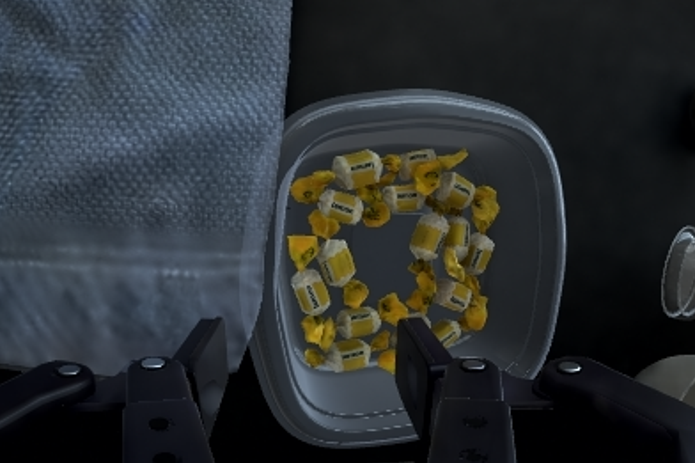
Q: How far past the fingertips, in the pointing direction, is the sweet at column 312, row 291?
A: About 10 cm, forward only.
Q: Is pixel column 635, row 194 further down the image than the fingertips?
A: No.
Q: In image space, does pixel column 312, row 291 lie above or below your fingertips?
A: In the photo, pixel column 312, row 291 is above the fingertips.
